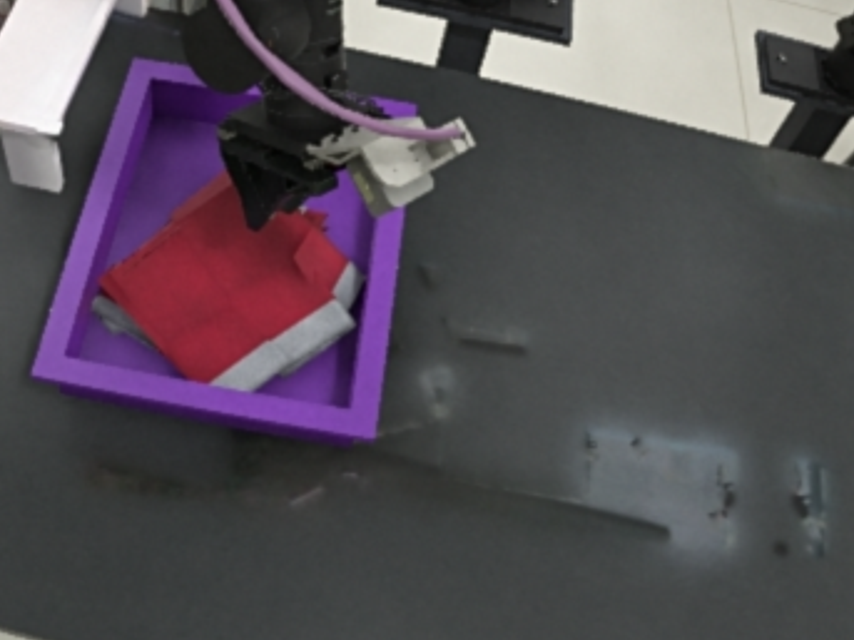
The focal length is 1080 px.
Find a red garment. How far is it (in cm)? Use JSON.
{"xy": [292, 302], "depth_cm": 92.8}
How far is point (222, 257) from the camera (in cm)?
92.2
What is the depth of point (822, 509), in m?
0.89
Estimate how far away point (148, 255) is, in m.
0.91
